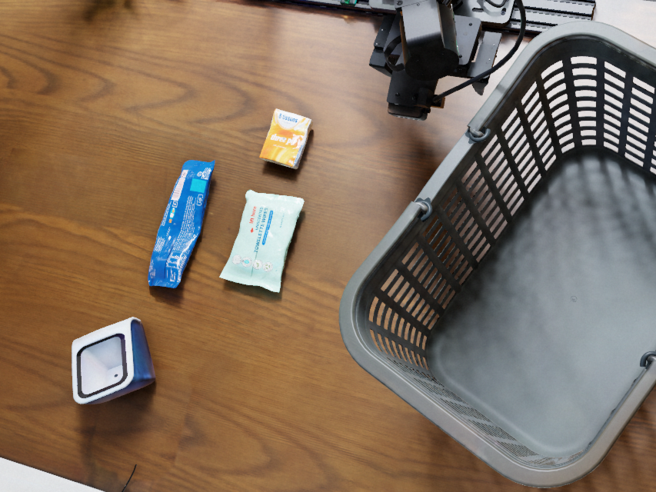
> What's the depth to the grey plastic basket at (537, 412)?
[A] 2.3 ft [B] 6.9 ft [C] 4.0 ft
[C] 4.0 ft
> What's the depth to the blue packet at (196, 184)?
[A] 4.7 ft [B] 47.5 ft [C] 10.1 ft [D] 21.9 ft
[A] 4.7 ft
> What's the depth to pixel (440, 63)?
[A] 1.9 ft [B] 3.5 ft
[B] 3.5 ft
> What's the depth to pixel (184, 141)?
[A] 21.7 ft [B] 10.3 ft [C] 45.8 ft [D] 4.9 ft
[D] 4.9 ft
> What's the depth to pixel (509, 324)?
[A] 6.9 ft [B] 1.5 ft [C] 4.1 ft [D] 2.4 ft
[C] 4.1 ft
